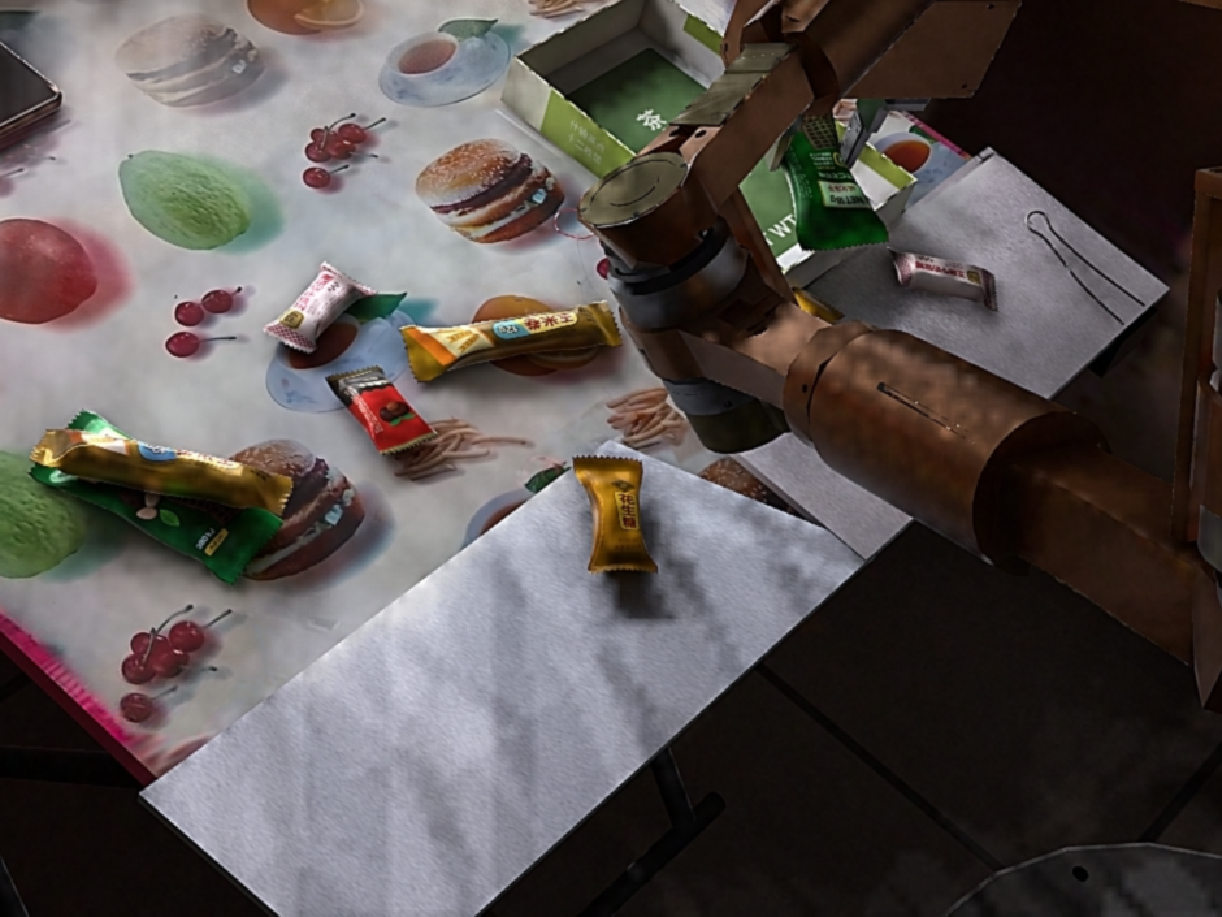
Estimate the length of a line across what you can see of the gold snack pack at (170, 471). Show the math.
True size ≈ 14.1 cm
Edges: (38, 444), (289, 496)
Apparent size = √((289 − 38)² + (496 − 444)²) = 256 px
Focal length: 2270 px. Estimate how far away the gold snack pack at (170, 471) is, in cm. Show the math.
Depth = focal length × true size / apparent size = 2270 × 14.1 / 256 = 125.0 cm
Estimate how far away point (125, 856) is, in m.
1.918
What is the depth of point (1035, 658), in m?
2.268
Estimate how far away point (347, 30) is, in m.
1.597
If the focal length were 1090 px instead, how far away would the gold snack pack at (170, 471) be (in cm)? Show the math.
Depth = focal length × true size / apparent size = 1090 × 14.1 / 256 = 60.0 cm
